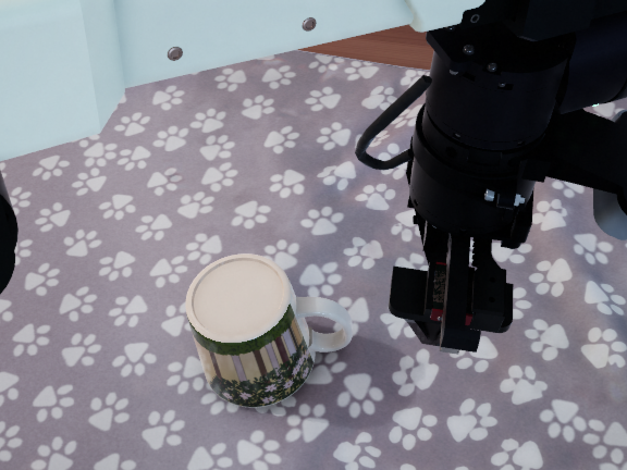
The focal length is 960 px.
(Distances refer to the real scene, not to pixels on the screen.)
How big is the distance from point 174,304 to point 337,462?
18.5 centimetres

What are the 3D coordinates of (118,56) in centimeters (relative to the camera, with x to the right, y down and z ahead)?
(-6.4, -5.8, 31.1)

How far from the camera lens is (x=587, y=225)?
0.73m

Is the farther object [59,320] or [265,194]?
[265,194]

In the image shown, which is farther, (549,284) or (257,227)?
(257,227)

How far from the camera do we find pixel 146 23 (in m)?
0.31

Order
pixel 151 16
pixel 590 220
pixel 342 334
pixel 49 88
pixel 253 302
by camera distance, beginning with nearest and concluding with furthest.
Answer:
pixel 49 88 < pixel 151 16 < pixel 253 302 < pixel 342 334 < pixel 590 220

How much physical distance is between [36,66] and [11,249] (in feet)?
0.23

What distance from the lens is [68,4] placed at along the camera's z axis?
27.3 cm

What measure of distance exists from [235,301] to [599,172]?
0.27 metres

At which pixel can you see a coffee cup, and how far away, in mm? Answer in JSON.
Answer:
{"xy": [268, 349], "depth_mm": 617}

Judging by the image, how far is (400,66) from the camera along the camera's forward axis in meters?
0.88

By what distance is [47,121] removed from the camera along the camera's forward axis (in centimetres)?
29.5

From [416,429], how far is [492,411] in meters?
0.05

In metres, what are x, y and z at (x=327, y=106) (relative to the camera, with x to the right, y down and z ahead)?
(0.012, -0.116, 0.860)

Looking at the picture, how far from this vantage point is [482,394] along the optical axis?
0.65m

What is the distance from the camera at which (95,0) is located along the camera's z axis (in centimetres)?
28.3

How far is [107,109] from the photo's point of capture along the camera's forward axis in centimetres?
30.8
